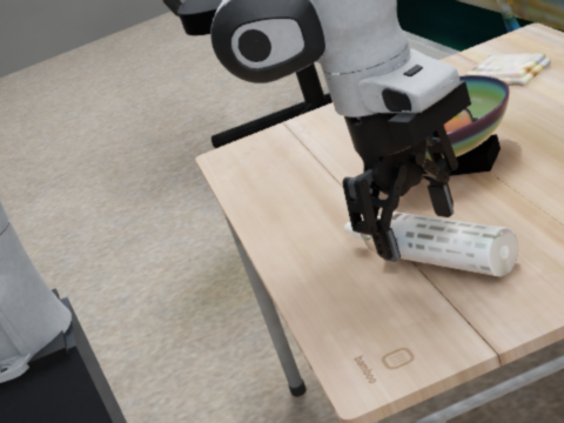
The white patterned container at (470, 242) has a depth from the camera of 3.3 feet.
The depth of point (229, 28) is 3.2 feet.
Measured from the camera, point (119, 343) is 7.1 feet away.
